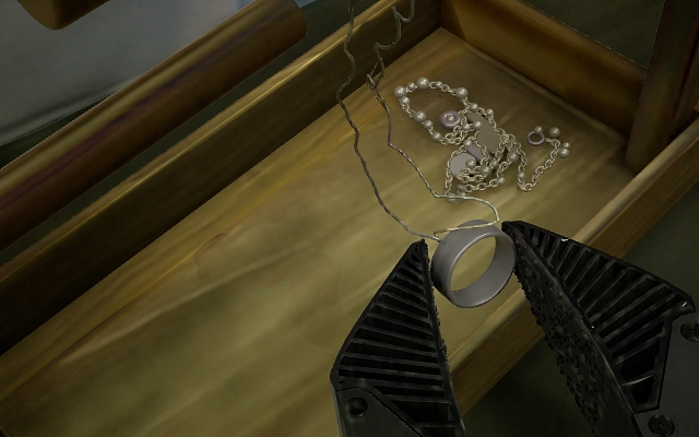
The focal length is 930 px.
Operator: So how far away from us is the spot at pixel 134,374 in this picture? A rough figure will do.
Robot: approx. 35 centimetres
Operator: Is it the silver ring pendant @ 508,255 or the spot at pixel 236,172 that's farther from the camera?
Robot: the spot at pixel 236,172
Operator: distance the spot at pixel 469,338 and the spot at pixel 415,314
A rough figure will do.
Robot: approx. 10 centimetres
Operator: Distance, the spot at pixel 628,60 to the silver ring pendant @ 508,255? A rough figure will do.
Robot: approx. 18 centimetres
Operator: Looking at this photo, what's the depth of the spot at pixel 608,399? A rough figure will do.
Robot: approx. 20 centimetres
